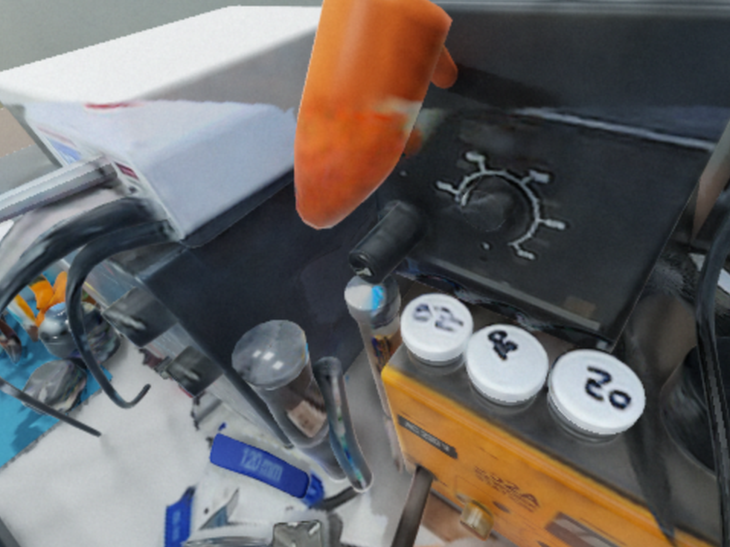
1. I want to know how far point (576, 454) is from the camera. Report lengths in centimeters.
12.4 cm
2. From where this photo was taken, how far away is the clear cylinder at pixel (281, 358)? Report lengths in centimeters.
14.6 cm
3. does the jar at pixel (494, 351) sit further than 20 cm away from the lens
no
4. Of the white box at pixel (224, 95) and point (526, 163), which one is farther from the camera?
the white box at pixel (224, 95)
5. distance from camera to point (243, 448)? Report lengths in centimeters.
27.3 cm
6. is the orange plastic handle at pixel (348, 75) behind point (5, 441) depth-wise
no
